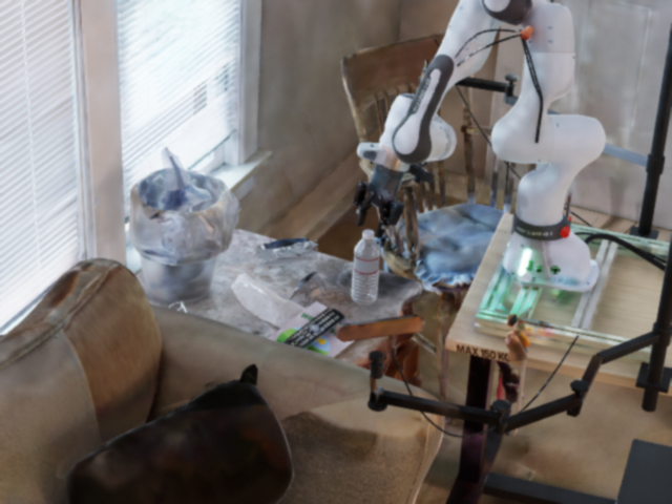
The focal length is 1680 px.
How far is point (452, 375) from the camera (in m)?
4.861
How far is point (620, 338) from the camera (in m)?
3.714
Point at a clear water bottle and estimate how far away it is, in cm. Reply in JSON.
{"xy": [362, 249], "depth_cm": 406.8}
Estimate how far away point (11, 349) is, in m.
3.400
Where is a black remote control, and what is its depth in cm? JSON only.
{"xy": [308, 335], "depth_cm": 394.7}
